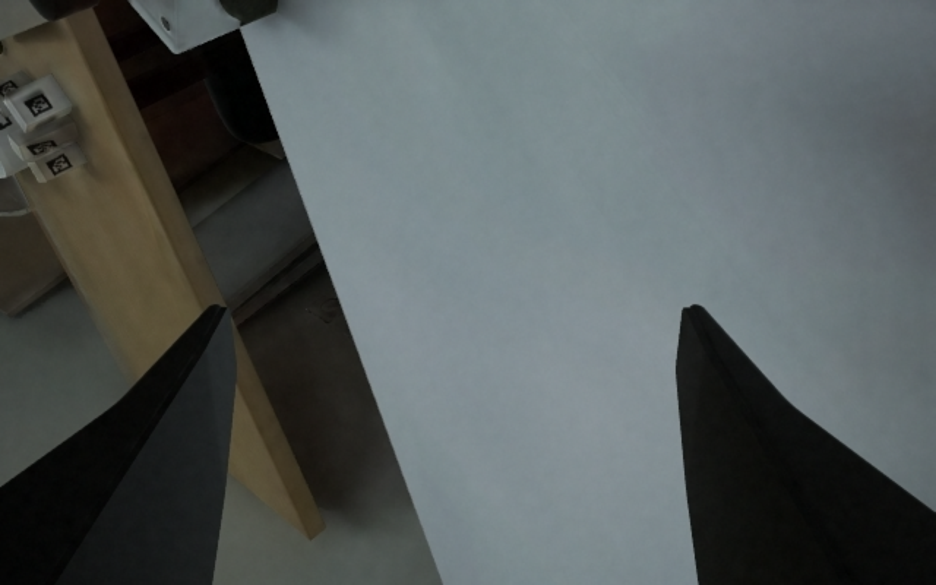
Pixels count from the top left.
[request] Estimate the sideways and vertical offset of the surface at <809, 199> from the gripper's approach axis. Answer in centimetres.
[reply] right by 10.4, down by 2.7
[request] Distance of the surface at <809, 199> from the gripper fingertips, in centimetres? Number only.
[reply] 17.3
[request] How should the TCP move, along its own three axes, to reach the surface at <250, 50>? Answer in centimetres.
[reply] left by 11.3, down by 3.0, forward by 36.8
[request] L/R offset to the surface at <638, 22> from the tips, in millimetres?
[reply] right by 55
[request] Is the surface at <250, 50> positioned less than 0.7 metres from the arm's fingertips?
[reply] yep
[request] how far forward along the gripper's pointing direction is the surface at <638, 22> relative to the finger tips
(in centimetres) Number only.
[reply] 17.1
